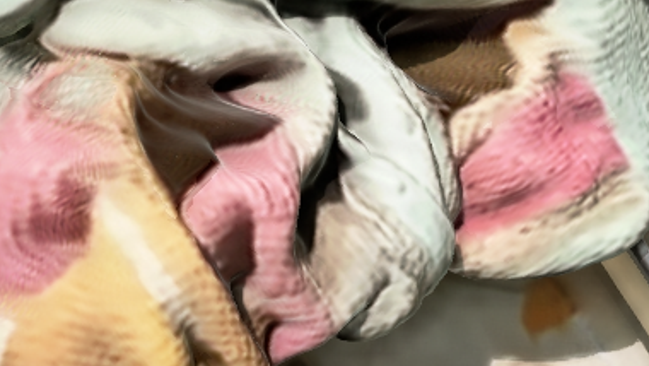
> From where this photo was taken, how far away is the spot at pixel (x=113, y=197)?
24.4 cm
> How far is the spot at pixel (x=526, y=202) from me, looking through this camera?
27.1 cm
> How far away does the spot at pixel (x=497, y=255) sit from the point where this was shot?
27.3 cm
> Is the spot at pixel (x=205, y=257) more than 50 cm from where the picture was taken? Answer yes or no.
no
